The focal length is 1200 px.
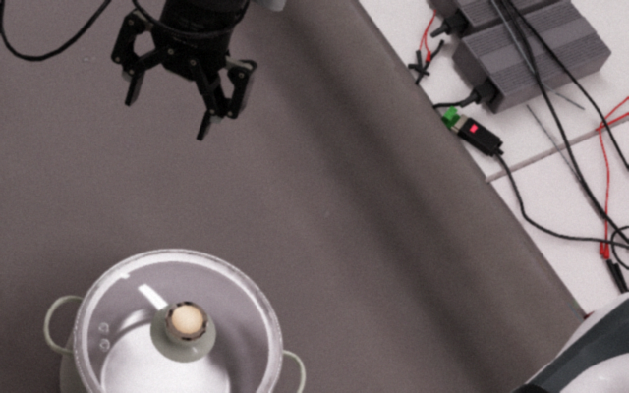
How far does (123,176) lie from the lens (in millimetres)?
1633

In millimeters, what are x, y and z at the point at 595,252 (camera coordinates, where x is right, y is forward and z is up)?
(413, 1772, -82)

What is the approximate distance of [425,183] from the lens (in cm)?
174.8

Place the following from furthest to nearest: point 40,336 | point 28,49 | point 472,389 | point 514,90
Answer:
point 514,90 > point 28,49 > point 472,389 > point 40,336

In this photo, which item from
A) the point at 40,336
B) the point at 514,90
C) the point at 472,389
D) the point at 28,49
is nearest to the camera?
the point at 40,336

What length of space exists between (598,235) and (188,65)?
2.667 ft

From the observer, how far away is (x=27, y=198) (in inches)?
62.21

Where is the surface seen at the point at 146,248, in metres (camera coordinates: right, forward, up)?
(-0.221, 1.584, -0.068)

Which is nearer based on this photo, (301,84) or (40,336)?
(40,336)

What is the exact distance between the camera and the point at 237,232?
1.630 metres

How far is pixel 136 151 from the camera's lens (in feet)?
5.441

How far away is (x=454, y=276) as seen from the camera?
167.6cm

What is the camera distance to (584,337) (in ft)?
2.485

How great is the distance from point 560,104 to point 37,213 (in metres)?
0.840

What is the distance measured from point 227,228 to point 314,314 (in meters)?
0.167

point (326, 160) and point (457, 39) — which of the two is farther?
point (457, 39)

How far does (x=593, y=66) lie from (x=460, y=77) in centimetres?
21.8

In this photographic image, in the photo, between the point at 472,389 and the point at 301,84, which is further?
the point at 301,84

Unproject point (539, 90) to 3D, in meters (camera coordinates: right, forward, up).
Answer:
(0.350, 1.874, 0.164)

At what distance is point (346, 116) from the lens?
1778 millimetres

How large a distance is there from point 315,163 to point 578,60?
475 mm

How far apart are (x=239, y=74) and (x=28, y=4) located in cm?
65.6

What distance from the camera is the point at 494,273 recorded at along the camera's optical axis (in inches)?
66.73
